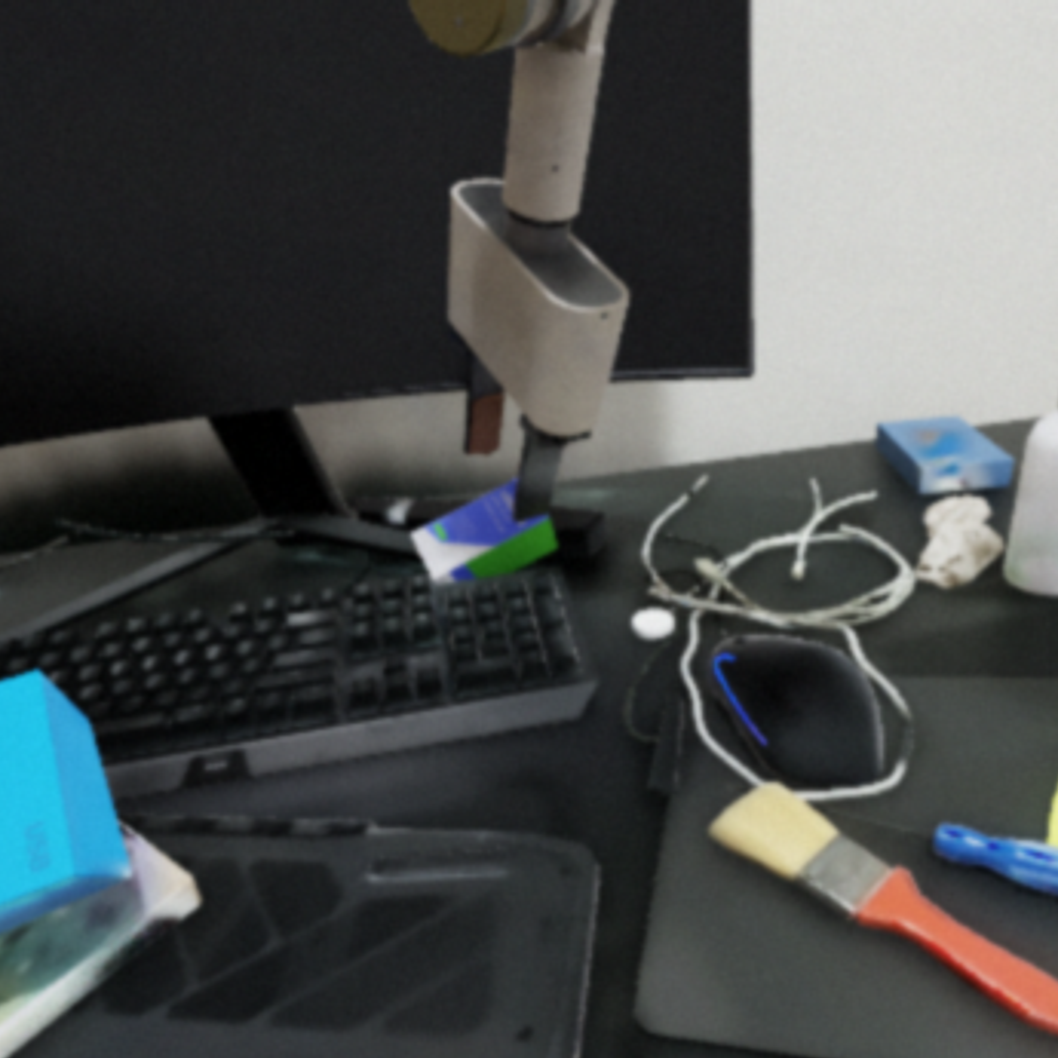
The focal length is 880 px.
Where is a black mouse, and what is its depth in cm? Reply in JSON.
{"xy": [814, 743], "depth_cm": 43.5}
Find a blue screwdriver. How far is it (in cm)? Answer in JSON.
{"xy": [1025, 860], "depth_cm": 37.3}
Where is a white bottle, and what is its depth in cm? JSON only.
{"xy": [1053, 470], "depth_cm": 54.4}
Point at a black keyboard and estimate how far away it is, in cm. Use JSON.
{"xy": [470, 636], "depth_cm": 54.4}
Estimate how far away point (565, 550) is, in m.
0.684
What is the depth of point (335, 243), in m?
0.620
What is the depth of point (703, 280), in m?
0.610
